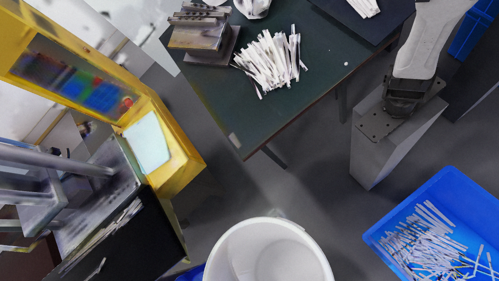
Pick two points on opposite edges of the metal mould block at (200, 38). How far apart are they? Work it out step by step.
True size ≈ 23.1 cm
Endpoints: (171, 36), (237, 42)
Size in the image = sqrt((237 - 171)^2 + (42 - 36)^2) = 66 px
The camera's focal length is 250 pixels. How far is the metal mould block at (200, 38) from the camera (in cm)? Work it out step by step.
Depth = focal length * true size / size in the image = 250 * 23.1 / 66 = 87.5 cm
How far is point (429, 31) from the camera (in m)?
0.358
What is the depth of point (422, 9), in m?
0.328
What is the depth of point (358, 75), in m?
1.597
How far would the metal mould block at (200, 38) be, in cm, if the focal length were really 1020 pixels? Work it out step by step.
Depth = focal length * true size / size in the image = 1020 * 23.1 / 66 = 357.0 cm
